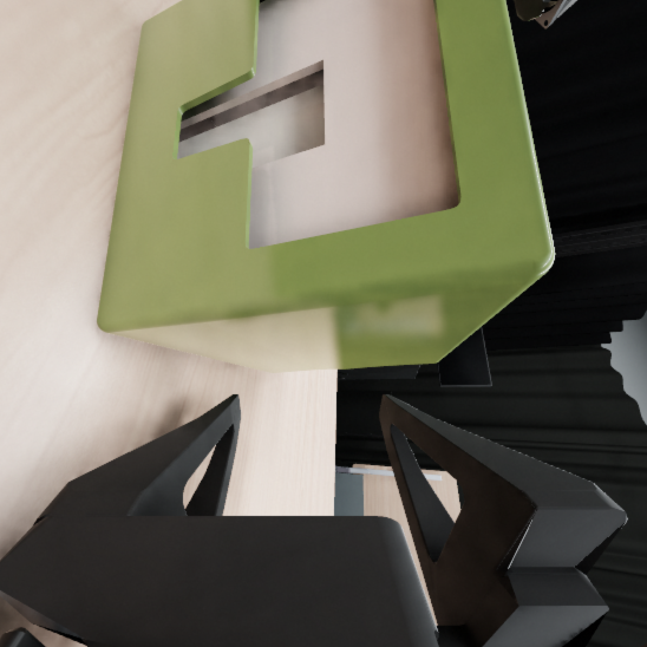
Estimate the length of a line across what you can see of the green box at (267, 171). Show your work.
Actual size ~ 12.7 cm
Endpoints: (119, 171), (539, 171)
Size in the image = 539 - 119 = 420 px
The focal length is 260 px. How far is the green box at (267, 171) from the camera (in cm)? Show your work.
Depth = focal length * actual size / size in the image = 260 * 12.7 / 420 = 7.9 cm
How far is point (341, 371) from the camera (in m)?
1.91
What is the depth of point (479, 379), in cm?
170.5
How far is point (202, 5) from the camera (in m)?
0.10
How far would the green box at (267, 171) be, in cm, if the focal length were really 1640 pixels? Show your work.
Depth = focal length * actual size / size in the image = 1640 * 12.7 / 420 = 49.6 cm
